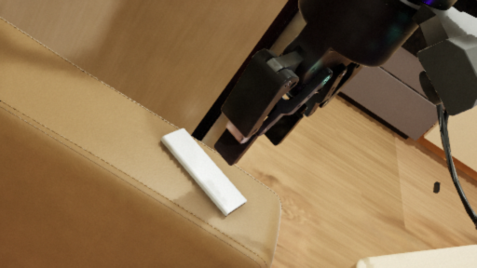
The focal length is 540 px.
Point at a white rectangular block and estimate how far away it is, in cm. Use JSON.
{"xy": [195, 158], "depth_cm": 49.0}
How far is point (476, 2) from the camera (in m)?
2.049
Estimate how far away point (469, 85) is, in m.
0.278
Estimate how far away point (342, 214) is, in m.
1.820
